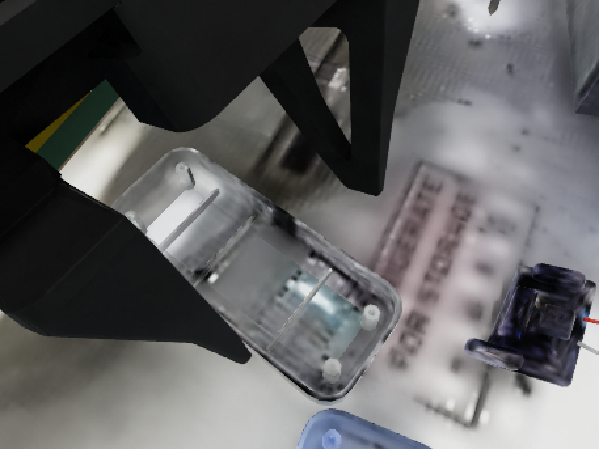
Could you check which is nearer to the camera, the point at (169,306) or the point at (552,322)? the point at (169,306)
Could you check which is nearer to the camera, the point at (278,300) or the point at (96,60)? the point at (96,60)
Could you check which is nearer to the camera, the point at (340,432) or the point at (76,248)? the point at (76,248)
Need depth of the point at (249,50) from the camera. 84 mm
